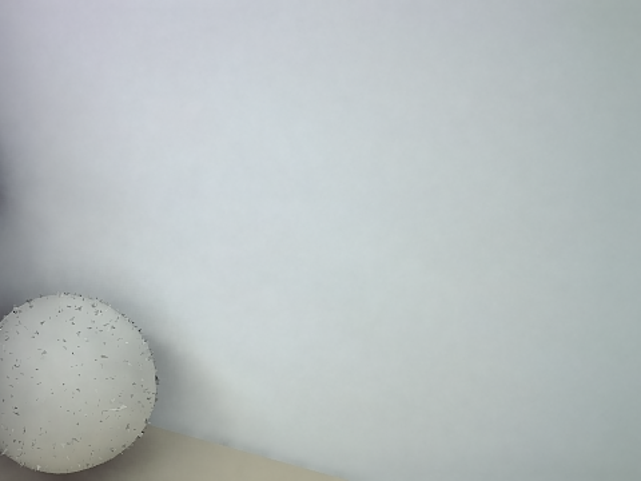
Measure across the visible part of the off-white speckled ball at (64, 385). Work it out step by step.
Real size: about 3.8 cm
Edge pixels: (27, 299), (98, 464)
Size in the image = sqrt((98 - 27)^2 + (464 - 299)^2) = 180 px
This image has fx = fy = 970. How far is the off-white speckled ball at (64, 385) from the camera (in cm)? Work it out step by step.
Distance from the camera = focal length * real size / size in the image = 970 * 3.8 / 180 = 20.5 cm
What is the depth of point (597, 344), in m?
0.191
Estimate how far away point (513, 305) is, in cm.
19.4
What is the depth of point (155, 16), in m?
0.201
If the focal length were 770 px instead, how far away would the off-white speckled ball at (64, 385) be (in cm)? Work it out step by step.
Distance from the camera = focal length * real size / size in the image = 770 * 3.8 / 180 = 16.3 cm
